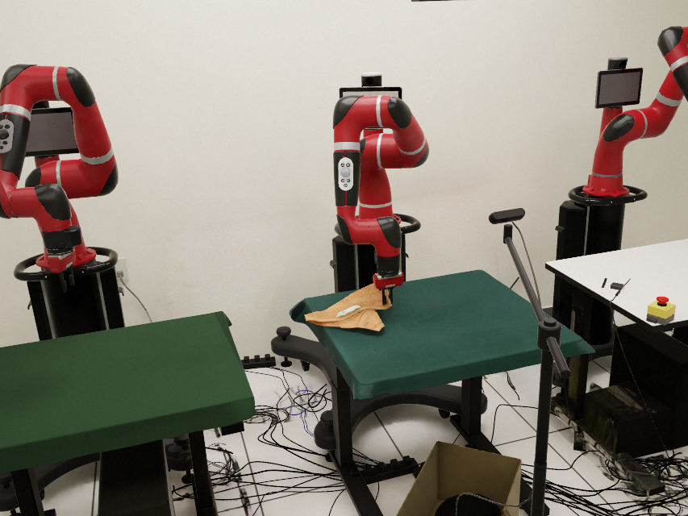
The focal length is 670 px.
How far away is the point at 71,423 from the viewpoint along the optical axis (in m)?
1.819

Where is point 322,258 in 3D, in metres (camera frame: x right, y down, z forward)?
(-0.115, 0.002, 3.562)

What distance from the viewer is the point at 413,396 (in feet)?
9.743

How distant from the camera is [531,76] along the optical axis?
359.6cm

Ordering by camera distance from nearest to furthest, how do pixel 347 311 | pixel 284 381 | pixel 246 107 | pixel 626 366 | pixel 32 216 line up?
pixel 32 216 < pixel 347 311 < pixel 626 366 < pixel 246 107 < pixel 284 381

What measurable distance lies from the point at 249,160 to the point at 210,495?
1.574m

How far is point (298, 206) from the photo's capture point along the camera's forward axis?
343.2cm

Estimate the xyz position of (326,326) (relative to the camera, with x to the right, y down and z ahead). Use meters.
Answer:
(-0.061, 0.234, 2.303)

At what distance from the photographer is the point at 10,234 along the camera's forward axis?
306.2 cm

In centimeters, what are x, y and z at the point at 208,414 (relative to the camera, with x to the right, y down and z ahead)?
(-37.8, 43.8, 187.7)

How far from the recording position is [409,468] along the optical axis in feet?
8.723

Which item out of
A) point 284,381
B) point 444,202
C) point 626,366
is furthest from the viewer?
point 444,202

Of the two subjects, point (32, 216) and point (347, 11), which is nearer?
point (32, 216)

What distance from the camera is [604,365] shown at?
3.400m

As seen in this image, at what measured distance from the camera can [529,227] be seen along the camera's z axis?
3.900m

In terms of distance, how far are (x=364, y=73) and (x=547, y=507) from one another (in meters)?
1.750

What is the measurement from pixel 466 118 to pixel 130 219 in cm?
179.8

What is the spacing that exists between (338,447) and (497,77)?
2099mm

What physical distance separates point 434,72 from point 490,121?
1.420ft

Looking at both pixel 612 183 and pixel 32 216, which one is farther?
pixel 612 183

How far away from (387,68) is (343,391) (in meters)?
1.676

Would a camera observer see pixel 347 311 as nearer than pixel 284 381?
Yes

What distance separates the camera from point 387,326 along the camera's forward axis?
229.2 centimetres
